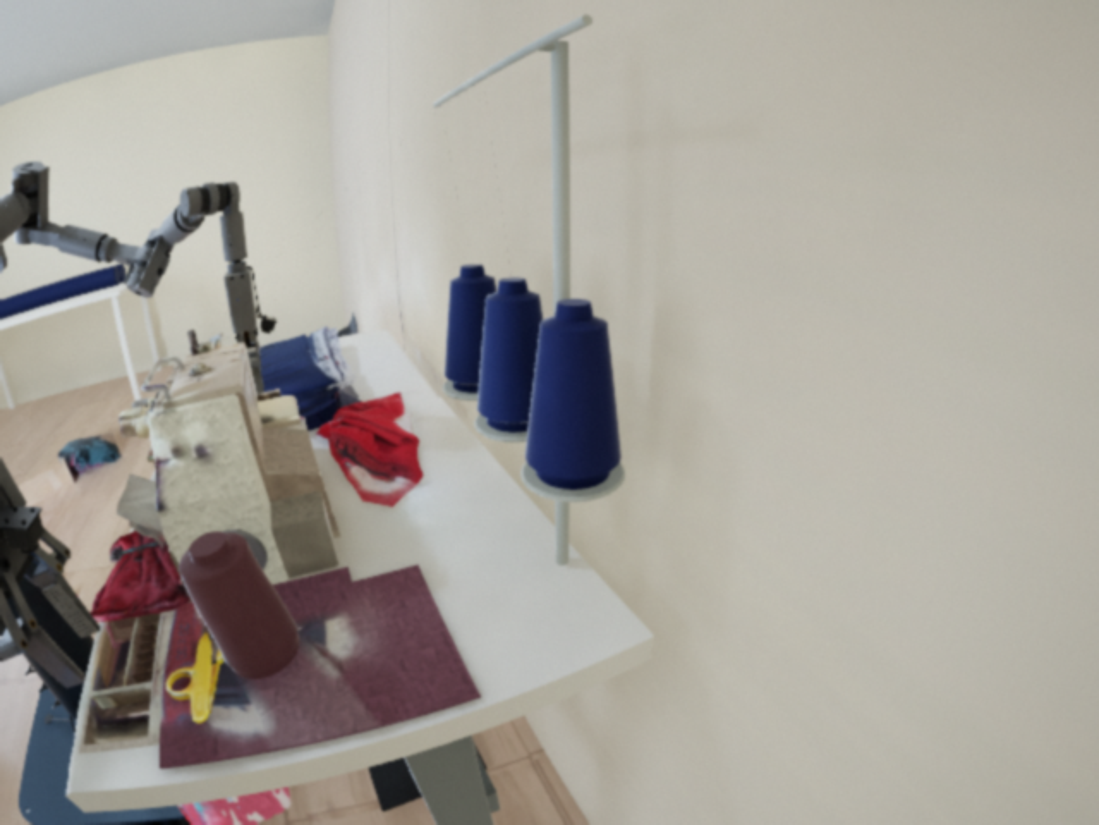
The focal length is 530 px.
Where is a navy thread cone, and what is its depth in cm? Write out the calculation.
Position in the image: (570, 397)
Endpoints: (573, 299), (573, 489)
Size in pixels = 489 - 299 = 190 px
True size: about 14.0 cm
Distance from the camera = focal length * true size / size in pixels = 530 * 14.0 / 190 = 39.1 cm
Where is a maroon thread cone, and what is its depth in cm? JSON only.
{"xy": [255, 638], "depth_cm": 35.3}
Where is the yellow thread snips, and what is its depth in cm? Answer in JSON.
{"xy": [206, 679], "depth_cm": 34.6}
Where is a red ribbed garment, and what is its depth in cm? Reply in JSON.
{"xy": [370, 430], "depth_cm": 74.8}
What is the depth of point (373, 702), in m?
0.36
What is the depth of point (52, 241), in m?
0.70
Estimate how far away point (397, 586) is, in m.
0.49
